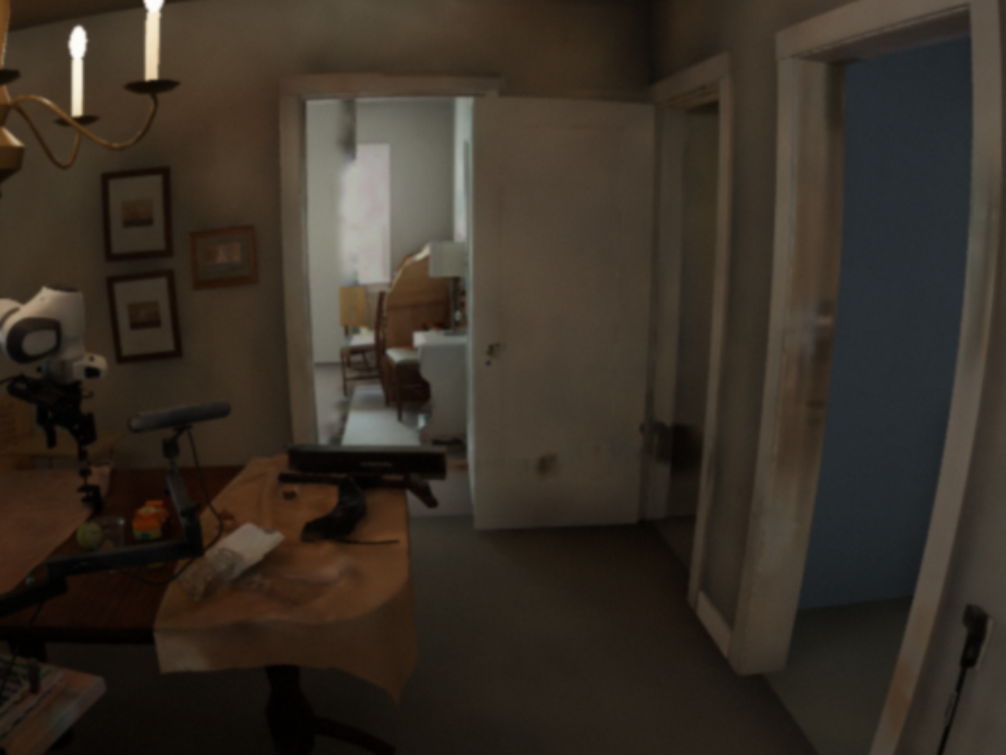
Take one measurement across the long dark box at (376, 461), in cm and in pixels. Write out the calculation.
True span ≈ 46.0 cm
Edge pixels: (289, 460), (446, 462)
Span in the image = √((446 - 289)² + (462 - 460)²) = 157 px
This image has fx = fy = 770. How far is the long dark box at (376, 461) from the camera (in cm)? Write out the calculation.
Depth = focal length · true span / span in the image = 770 · 46.0 / 157 = 225.6 cm
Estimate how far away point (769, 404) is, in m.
2.22
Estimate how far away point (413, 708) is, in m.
2.34
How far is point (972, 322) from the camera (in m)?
1.27
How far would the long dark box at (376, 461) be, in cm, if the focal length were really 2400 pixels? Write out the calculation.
Depth = focal length · true span / span in the image = 2400 · 46.0 / 157 = 703.2 cm
